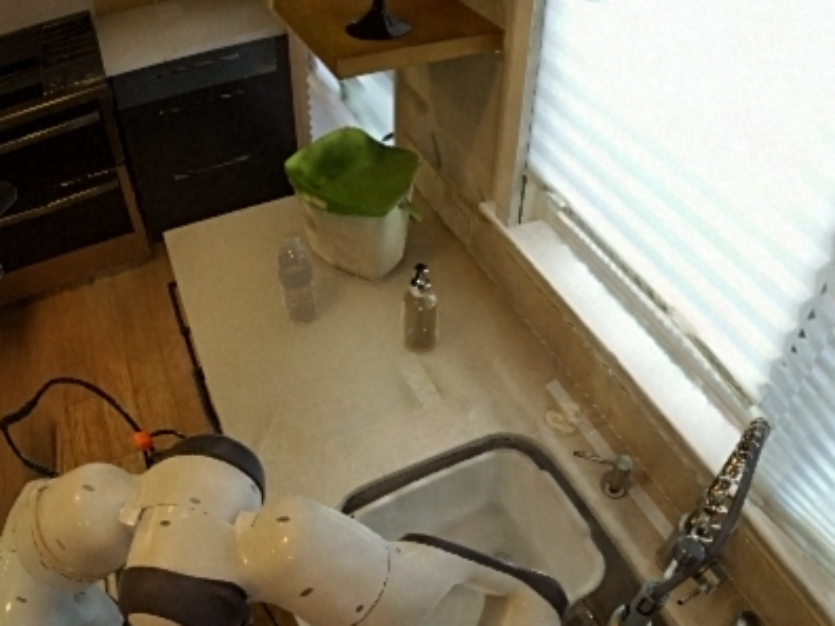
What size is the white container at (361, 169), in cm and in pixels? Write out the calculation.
True size ≈ 27.2 cm
Edges: (284, 170), (406, 223)
Apparent size = √((406 - 284)² + (223 - 170)²) = 133 px
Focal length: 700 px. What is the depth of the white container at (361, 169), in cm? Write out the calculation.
Depth = focal length · true size / apparent size = 700 · 27.2 / 133 = 143.2 cm
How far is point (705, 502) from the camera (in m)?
0.868
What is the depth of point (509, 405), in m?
1.228
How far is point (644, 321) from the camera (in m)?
1.166
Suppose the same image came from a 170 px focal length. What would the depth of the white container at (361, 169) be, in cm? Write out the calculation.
Depth = focal length · true size / apparent size = 170 · 27.2 / 133 = 34.8 cm
